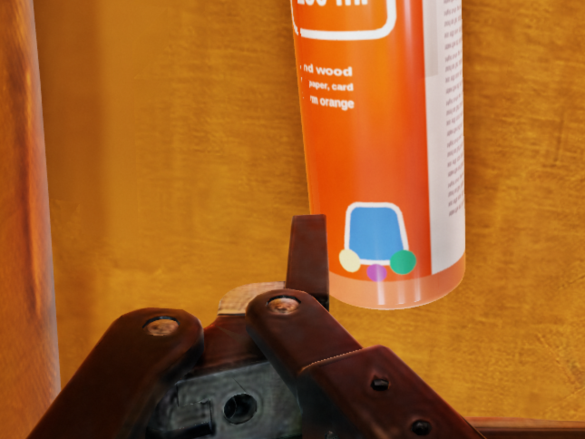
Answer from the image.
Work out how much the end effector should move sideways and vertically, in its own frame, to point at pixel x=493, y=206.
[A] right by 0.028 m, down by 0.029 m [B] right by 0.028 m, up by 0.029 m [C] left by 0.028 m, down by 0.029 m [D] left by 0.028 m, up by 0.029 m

A

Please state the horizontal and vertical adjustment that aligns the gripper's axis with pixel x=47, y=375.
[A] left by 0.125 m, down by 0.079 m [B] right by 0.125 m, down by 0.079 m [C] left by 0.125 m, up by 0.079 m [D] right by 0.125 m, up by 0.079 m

A

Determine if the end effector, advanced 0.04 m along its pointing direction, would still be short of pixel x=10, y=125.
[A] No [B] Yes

B

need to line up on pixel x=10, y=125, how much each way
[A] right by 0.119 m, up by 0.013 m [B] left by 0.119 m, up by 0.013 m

B

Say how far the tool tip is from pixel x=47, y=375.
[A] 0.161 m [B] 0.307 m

A

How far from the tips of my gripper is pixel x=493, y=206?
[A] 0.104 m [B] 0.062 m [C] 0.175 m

A

